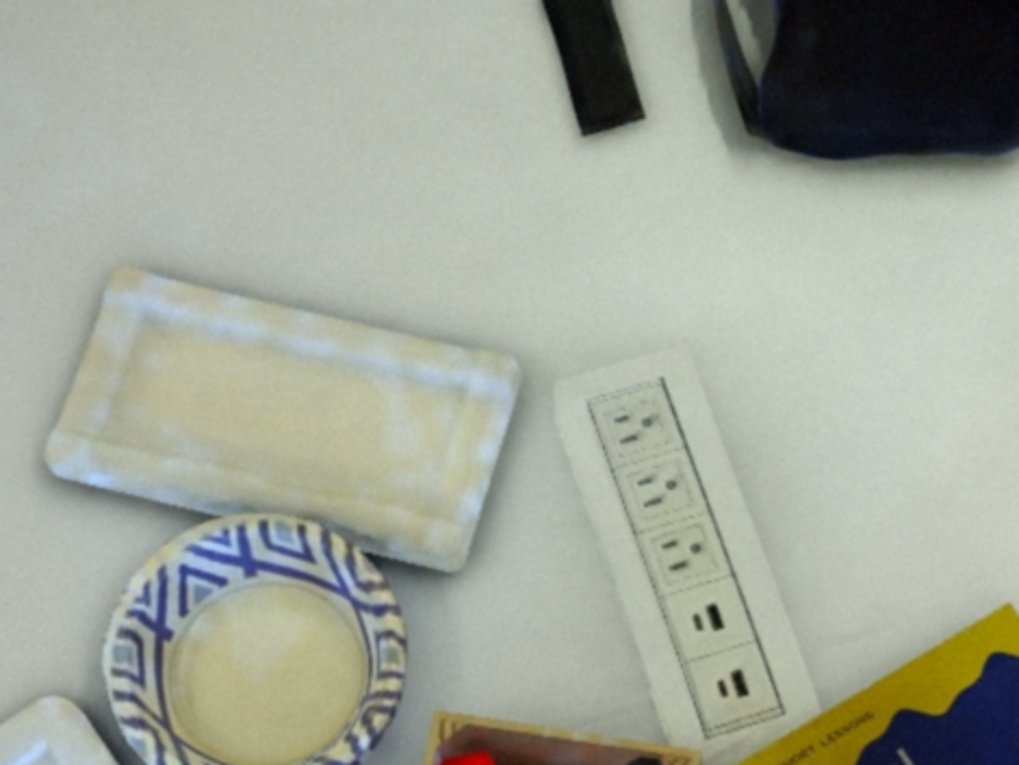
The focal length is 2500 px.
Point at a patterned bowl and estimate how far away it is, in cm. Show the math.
Position in the image: (267, 681)
Edges: (104, 658), (407, 658)
Size in the image = 407 - 104 = 303 px
Real size ≈ 15.1 cm
Distance from the camera = focal length · real size / size in the image = 2500 · 15.1 / 303 = 124.6 cm
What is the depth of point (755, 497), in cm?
131.5
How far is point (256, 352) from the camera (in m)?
1.33
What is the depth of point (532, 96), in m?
1.40
